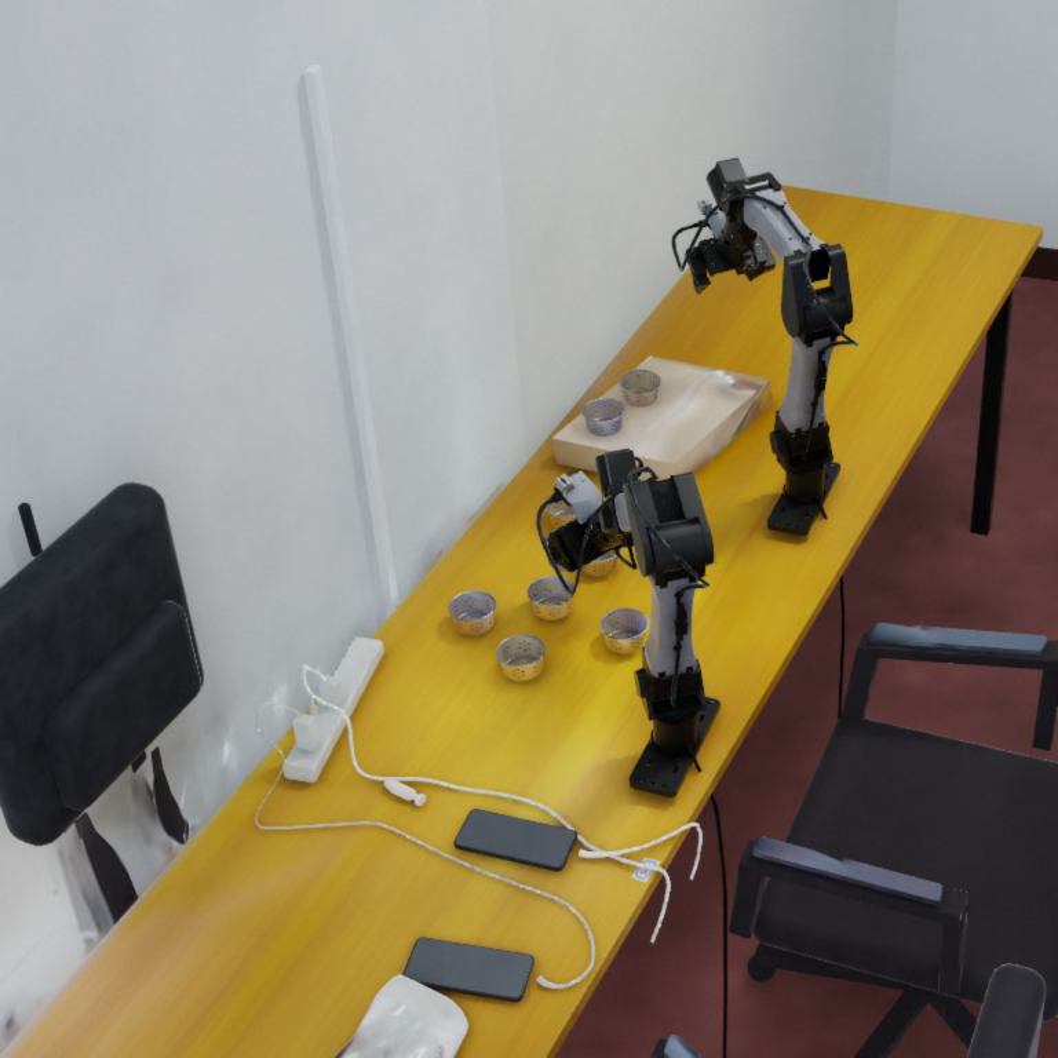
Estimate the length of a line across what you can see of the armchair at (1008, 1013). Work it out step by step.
Real span: about 6.7 cm
Opposite edges: (980, 1009), (1042, 1018)
Span in pixels = sqrt((1042 - 980)^2 + (1018 - 1009)^2) = 63 px
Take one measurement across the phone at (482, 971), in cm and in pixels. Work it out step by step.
Real span: about 15.8 cm
Opposite edges: (408, 959), (528, 979)
Span in pixels = sqrt((528 - 408)^2 + (979 - 959)^2) = 122 px
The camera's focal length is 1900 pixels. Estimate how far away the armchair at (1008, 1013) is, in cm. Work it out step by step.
Distance = focal length * real span / span in pixels = 1900 * 6.7 / 63 = 202.1 cm
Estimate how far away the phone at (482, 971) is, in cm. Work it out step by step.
Distance = focal length * real span / span in pixels = 1900 * 15.8 / 122 = 246.1 cm
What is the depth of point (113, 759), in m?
2.261
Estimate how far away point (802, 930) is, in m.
2.809
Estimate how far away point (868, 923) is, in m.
2.801
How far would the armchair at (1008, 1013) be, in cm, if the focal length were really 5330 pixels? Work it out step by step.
Distance = focal length * real span / span in pixels = 5330 * 6.7 / 63 = 566.8 cm
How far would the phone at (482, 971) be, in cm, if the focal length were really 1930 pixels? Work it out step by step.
Distance = focal length * real span / span in pixels = 1930 * 15.8 / 122 = 250.0 cm
